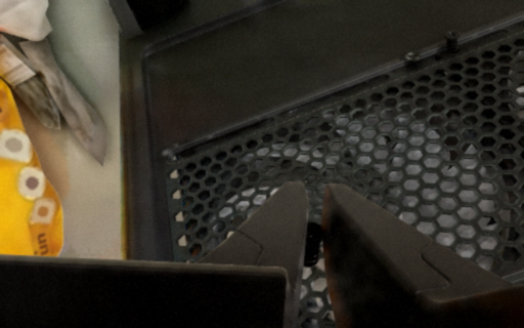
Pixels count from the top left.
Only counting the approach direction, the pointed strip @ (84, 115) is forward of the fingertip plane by 22.9 centimetres.
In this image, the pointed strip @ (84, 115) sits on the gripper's left.
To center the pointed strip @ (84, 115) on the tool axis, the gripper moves 14.0 centimetres left and 5.2 centimetres down.
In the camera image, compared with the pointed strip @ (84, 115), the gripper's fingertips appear lower.
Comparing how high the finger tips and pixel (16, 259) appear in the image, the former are higher.
